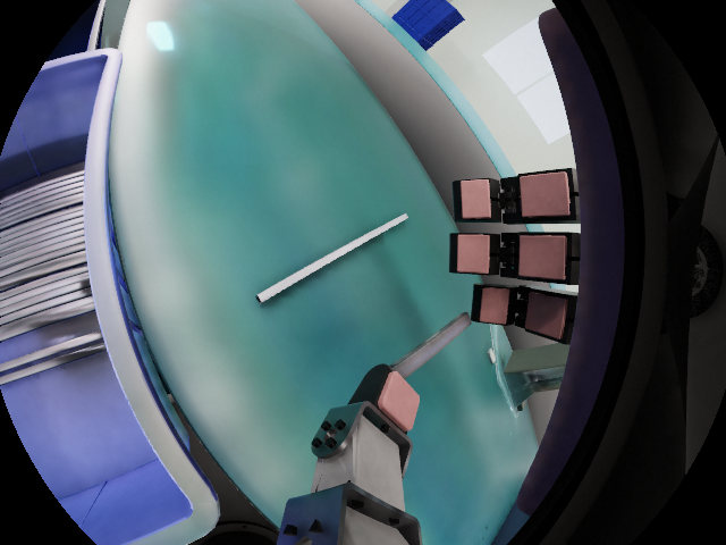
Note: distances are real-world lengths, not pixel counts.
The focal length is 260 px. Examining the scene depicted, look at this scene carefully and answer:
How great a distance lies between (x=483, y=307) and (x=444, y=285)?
12.5 centimetres

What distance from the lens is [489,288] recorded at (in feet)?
0.52

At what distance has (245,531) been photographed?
0.26 m

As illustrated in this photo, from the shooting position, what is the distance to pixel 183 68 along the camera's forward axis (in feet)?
0.52

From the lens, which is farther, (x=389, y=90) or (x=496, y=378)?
(x=389, y=90)

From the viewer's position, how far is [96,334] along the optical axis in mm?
162

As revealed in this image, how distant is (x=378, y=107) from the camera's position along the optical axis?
0.35 metres

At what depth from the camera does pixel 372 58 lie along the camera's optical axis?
44.5 cm

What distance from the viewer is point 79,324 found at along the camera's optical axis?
153 mm

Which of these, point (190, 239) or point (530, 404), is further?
point (530, 404)

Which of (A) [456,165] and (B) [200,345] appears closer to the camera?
(B) [200,345]

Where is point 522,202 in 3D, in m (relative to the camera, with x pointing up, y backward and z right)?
(0.039, -0.125, 0.089)

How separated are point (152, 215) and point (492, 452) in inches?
16.58

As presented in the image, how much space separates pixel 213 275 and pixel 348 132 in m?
0.22

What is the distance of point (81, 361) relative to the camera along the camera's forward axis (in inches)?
5.63

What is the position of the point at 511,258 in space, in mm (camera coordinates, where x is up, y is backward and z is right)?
(9, -145, 92)

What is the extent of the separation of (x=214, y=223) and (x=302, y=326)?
3.56 inches
